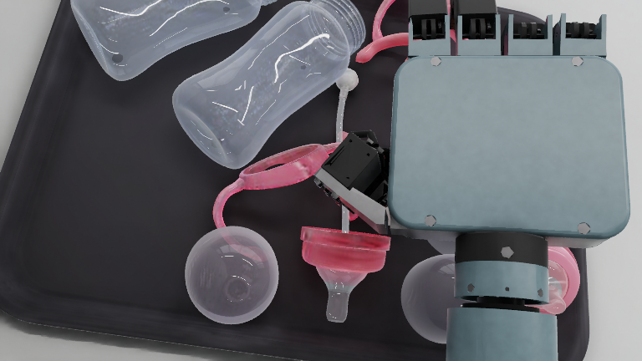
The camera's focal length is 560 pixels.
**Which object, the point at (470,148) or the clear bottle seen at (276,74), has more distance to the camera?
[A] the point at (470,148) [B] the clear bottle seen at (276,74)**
B

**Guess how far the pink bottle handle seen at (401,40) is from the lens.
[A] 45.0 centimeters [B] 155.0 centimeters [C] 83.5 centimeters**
A

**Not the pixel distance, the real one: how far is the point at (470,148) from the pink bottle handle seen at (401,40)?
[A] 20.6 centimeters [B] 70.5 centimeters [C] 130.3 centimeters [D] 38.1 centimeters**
A

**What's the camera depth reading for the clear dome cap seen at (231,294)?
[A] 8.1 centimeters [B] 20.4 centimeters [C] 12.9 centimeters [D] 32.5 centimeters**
D

